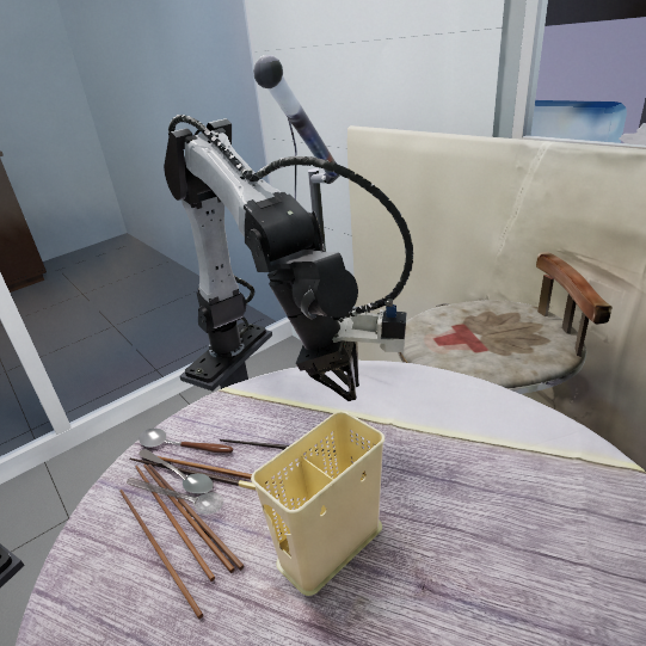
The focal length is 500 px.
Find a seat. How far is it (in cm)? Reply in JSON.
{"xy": [460, 332], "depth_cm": 118.3}
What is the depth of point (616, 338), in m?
1.16
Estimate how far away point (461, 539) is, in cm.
61.4
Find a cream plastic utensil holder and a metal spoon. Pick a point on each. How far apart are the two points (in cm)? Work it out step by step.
Cream plastic utensil holder: at (346, 516), depth ≈ 57.3 cm
Metal spoon: at (153, 437), depth ≈ 85.5 cm
Gap in the image plane ≈ 28.4 cm
Depth gap = 85.5 - 57.3 = 28.2 cm
Total distance = sqrt(gap in the image plane^2 + depth gap^2) = sqrt(28.4^2 + 28.2^2) = 40.0 cm
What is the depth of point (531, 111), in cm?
118.1
